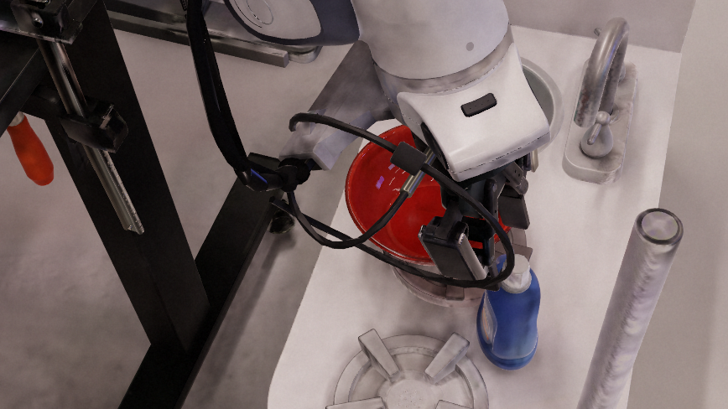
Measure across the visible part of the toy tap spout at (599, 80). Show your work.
Real size: about 9.9 cm
Edge pixels: (589, 126), (616, 15)
Size in pixels = sqrt((616 - 589)^2 + (126 - 15)^2) = 114 px
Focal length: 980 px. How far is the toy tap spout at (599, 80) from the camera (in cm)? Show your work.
Distance from the camera = focal length * real size / size in pixels = 980 * 9.9 / 114 = 85.1 cm
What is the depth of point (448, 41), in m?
0.566
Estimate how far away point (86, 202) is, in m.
1.023
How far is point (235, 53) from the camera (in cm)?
168.8
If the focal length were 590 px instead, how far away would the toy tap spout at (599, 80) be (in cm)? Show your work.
Distance from the camera = focal length * real size / size in pixels = 590 * 9.9 / 114 = 51.2 cm
